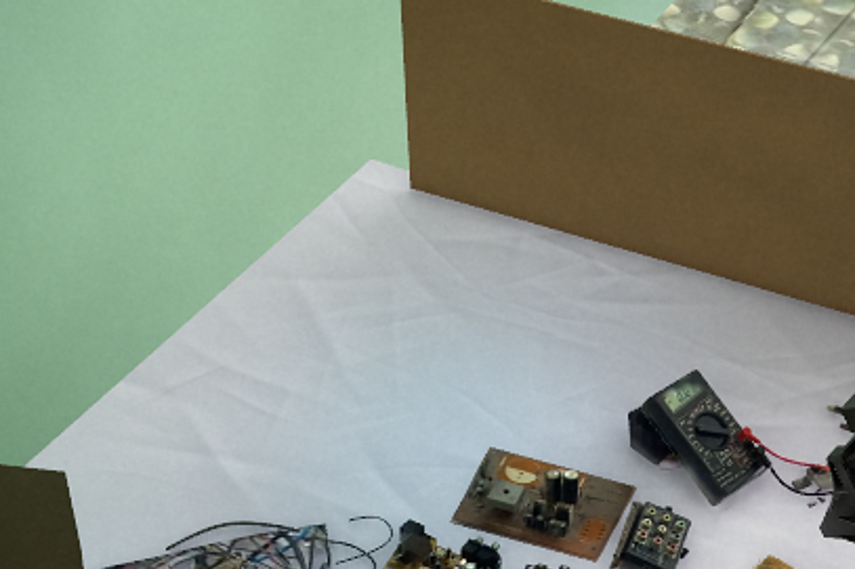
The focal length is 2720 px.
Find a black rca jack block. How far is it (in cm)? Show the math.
Position in the image: (652, 538)
Endpoints: (622, 533), (686, 554)
Apparent span = sqrt((686 - 622)**2 + (554 - 533)**2) = 67 px
Actual span ~ 6.7 cm
Depth = focal length * actual span / apparent span = 2720 * 6.7 / 67 = 272.0 cm
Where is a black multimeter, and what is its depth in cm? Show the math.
Position in the image: (690, 406)
Endpoints: (667, 386), (741, 486)
Apparent span = sqrt((741 - 667)**2 + (486 - 386)**2) = 124 px
Actual span ~ 12.5 cm
Depth = focal length * actual span / apparent span = 2720 * 12.5 / 124 = 274.2 cm
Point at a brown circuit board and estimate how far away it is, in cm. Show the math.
Position in the image: (540, 511)
Endpoints: (470, 485), (617, 524)
Apparent span = sqrt((617 - 470)**2 + (524 - 485)**2) = 152 px
Actual span ~ 15.8 cm
Depth = focal length * actual span / apparent span = 2720 * 15.8 / 152 = 282.7 cm
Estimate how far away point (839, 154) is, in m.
2.82
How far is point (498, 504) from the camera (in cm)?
271.2
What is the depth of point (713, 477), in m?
2.72
